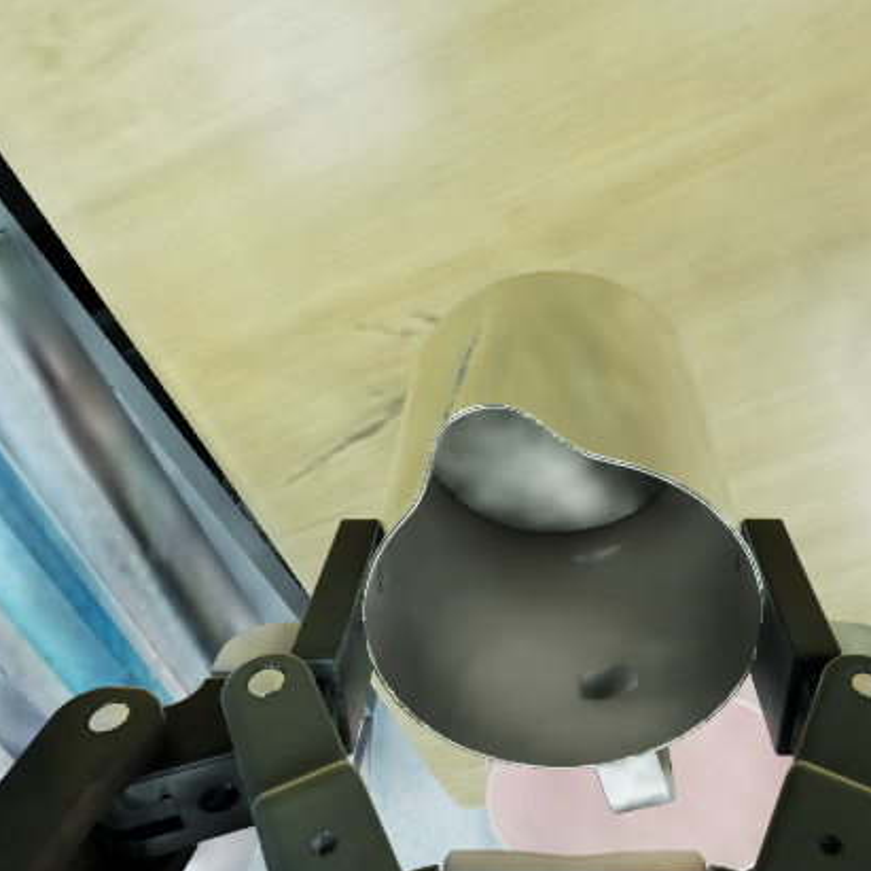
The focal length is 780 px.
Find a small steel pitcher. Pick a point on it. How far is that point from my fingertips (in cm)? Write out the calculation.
Where the fingertips would meet: pixel (559, 543), depth ≈ 15.7 cm
Small steel pitcher: pixel (579, 636), depth ≈ 18.2 cm
Forward = object depth - fingertip depth = 18.2 - 15.7 = 2.5 cm
Right of the fingertips ≈ 0.6 cm
Down from the fingertips ≈ 2.5 cm
Straight-line distance = sqrt(forward^2 + right^2 + down^2) = sqrt(2.5^2 + 0.6^2 + 2.5^2) = 3.6 cm
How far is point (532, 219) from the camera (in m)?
0.29
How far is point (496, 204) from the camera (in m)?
0.29
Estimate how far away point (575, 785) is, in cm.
37.4
